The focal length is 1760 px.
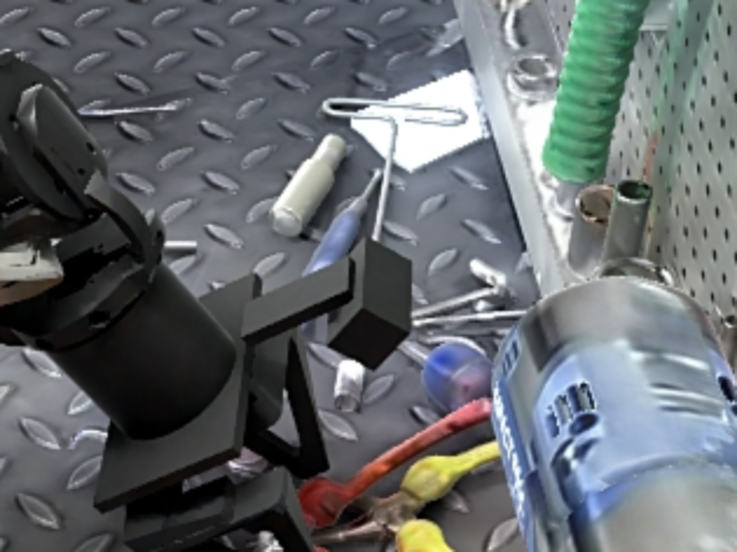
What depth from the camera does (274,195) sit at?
97.3 centimetres

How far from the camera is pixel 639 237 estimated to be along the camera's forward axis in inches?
32.59

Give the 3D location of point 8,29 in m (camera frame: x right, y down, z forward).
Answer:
(-0.217, -0.148, 1.084)

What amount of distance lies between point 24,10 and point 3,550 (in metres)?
0.440

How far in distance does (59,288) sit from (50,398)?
17.1 centimetres

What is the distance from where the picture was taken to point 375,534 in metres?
0.776

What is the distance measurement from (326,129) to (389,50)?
0.308 feet

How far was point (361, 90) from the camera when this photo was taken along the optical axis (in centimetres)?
105.6

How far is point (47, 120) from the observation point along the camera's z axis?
615 millimetres

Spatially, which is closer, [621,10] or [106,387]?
[106,387]

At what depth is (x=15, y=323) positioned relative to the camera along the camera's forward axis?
66.2 cm

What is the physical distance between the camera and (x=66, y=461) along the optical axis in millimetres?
807

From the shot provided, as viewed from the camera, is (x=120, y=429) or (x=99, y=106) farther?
(x=99, y=106)

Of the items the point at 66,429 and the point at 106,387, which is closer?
the point at 106,387

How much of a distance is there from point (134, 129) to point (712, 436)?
1.995 ft

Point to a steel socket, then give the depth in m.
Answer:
(623, 239), 0.826 m

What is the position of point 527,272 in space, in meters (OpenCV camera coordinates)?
(0.085, -0.002, 0.933)

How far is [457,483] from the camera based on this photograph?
31.93 inches
